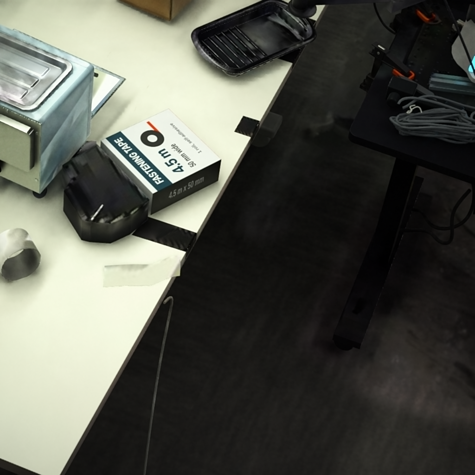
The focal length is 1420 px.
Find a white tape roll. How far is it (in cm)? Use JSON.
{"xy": [26, 257], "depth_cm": 245.1}
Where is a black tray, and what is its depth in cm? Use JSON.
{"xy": [258, 41], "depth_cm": 290.7}
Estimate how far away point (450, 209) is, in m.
3.735
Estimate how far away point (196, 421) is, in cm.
320.3
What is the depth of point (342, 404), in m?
3.280
